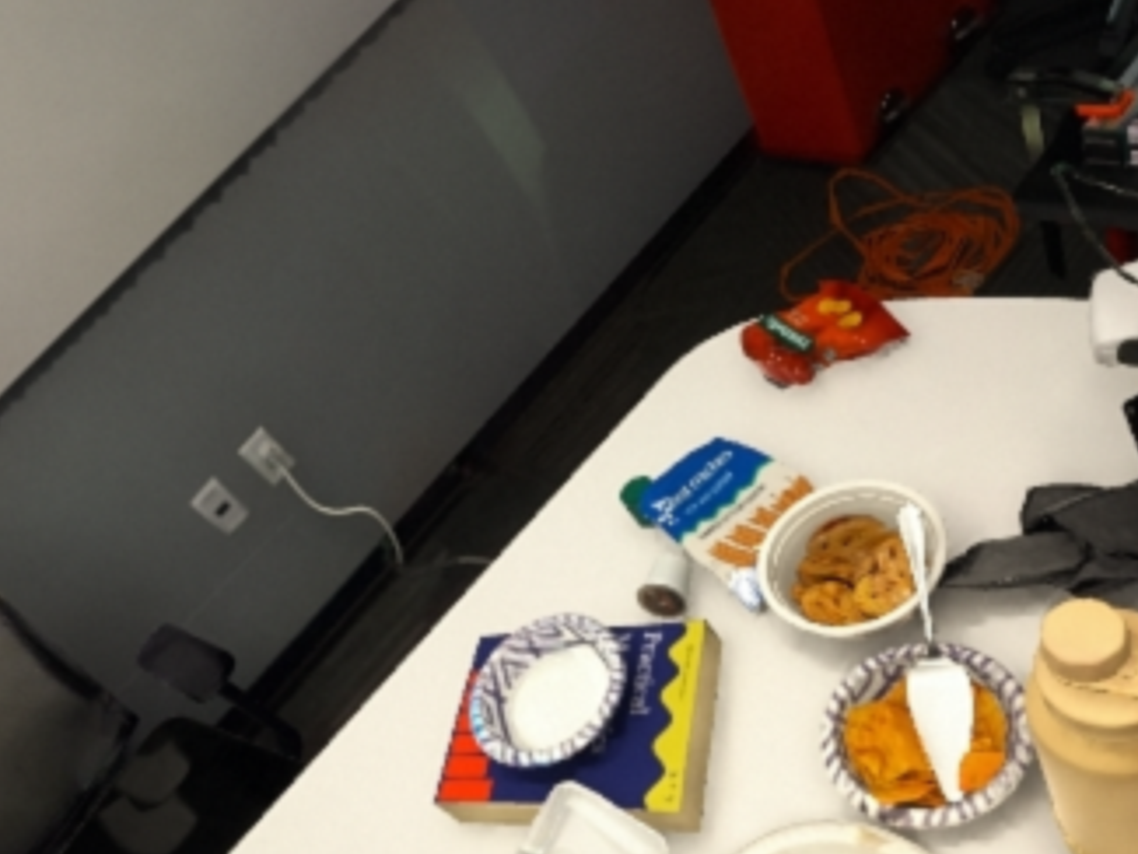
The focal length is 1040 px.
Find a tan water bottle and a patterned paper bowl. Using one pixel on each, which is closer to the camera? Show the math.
Tan water bottle: at (1129, 803), depth ≈ 57.2 cm
Patterned paper bowl: at (586, 677), depth ≈ 94.5 cm
Depths: 57.2 < 94.5
Answer: tan water bottle
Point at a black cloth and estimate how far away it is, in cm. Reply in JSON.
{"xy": [1097, 523], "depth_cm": 76.2}
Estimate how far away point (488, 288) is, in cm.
231.1
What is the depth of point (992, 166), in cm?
218.5
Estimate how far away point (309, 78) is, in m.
1.886
